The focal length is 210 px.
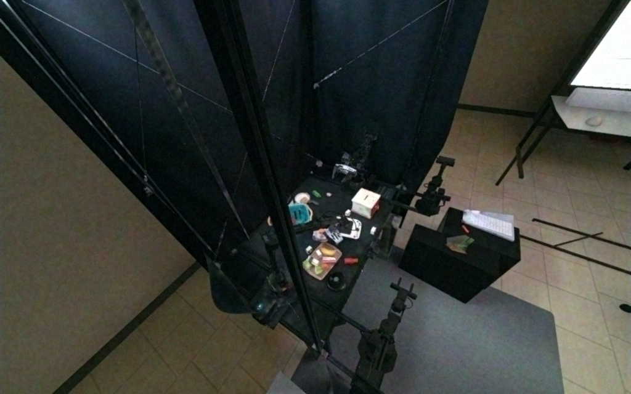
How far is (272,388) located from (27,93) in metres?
1.709

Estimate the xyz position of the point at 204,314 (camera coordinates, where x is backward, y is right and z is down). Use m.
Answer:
(-1.781, -0.953, 1.011)

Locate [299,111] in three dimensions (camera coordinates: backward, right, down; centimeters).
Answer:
(-144.6, -11.4, -60.1)

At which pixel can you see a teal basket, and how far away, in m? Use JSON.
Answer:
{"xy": [303, 206], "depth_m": 1.399}

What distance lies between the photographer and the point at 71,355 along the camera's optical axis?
1.421 metres

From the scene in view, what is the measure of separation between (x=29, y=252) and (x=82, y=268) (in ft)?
0.886

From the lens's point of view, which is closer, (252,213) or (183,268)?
(252,213)

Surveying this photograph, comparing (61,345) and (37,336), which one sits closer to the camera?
(37,336)

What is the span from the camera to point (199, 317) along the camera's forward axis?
176.3 cm

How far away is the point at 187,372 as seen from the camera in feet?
4.936

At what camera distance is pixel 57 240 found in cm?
118.1

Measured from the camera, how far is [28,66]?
510 mm

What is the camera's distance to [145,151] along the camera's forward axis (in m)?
0.766

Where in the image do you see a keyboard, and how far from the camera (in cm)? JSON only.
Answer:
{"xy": [473, 218], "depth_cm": 164.5}

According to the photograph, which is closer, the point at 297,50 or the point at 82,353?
the point at 297,50

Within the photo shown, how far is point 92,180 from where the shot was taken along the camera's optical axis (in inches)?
48.11

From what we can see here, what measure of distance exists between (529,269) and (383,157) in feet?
5.615

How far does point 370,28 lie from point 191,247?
148.4 cm

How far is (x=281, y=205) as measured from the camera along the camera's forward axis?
0.262 metres
